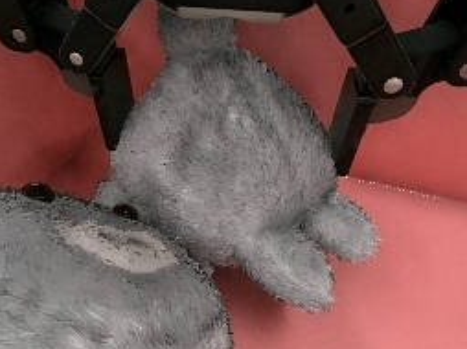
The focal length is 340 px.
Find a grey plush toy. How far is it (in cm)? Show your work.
Position in the image: (193, 153)
Edge pixels: (138, 97), (371, 219)
Size in pixels = √((371 − 138)² + (219 − 97)²) = 263 px
Actual size ≈ 9.9 cm
Depth = focal length × actual size ÷ size in pixels = 340 × 9.9 ÷ 263 = 12.8 cm
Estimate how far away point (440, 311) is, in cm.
13.8
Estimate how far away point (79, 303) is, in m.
0.066
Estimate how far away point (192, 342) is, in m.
0.080
